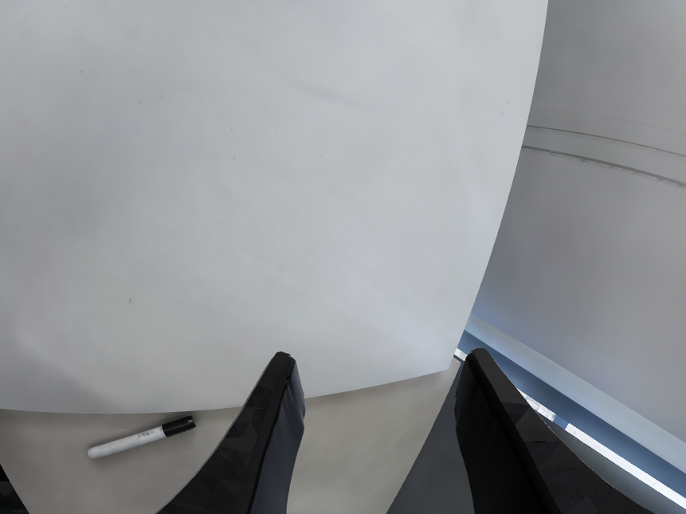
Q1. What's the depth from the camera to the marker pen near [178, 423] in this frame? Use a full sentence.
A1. The distance between the lens and the marker pen near [178, 423] is 31.9 centimetres.

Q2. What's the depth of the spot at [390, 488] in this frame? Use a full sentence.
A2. The distance between the lens and the spot at [390, 488] is 66.2 centimetres.

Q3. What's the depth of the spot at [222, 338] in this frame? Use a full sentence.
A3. The distance between the lens and the spot at [222, 338] is 31.8 centimetres.

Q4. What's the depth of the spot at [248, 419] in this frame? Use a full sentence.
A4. The distance between the lens and the spot at [248, 419] is 6.4 centimetres.

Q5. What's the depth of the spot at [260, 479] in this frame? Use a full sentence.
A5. The distance between the lens and the spot at [260, 479] is 5.3 centimetres.

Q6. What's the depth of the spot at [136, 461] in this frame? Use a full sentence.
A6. The distance between the lens and the spot at [136, 461] is 31.3 centimetres.

